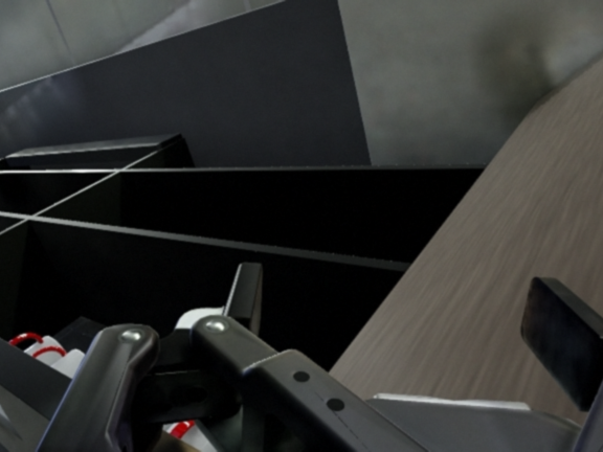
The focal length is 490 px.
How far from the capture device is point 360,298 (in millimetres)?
678

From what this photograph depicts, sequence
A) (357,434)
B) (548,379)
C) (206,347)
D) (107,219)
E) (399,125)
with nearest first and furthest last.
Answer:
(357,434) < (206,347) < (548,379) < (399,125) < (107,219)

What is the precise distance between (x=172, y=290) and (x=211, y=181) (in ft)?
1.164

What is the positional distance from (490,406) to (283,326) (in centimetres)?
73.9

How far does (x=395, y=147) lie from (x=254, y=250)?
605mm

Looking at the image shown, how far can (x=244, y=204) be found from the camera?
1.210 metres

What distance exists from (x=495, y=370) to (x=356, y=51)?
40.76 inches

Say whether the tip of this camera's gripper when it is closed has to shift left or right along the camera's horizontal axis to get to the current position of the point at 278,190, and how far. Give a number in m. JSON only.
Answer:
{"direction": "left", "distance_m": 0.082}

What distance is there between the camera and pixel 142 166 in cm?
153.7

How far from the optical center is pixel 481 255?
41.5cm

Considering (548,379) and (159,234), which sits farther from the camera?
(159,234)

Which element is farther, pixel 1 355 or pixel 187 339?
pixel 1 355

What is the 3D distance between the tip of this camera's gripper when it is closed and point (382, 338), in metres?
0.266

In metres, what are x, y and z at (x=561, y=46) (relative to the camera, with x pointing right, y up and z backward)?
(0.477, 0.331, -0.932)

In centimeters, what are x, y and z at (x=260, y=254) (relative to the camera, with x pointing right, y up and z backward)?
(-6.6, -4.5, -75.8)

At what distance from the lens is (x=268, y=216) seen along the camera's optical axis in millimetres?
1180

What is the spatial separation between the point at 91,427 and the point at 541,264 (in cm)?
29.5

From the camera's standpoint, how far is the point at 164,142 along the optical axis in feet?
5.268

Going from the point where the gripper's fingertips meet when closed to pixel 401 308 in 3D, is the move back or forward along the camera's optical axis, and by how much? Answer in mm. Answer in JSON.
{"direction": "forward", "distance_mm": 288}

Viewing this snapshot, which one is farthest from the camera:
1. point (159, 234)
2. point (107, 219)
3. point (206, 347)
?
point (107, 219)

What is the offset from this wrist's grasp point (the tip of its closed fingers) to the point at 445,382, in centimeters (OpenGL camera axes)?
(4.9, -6.6, -9.9)

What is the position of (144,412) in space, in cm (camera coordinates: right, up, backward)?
(-3.5, -4.2, -10.7)

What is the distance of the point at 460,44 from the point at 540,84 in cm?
17.6

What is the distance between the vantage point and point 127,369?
9.4 centimetres

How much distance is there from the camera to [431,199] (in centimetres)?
90.3

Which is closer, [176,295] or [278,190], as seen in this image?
[176,295]

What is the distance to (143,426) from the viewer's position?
4.24 inches
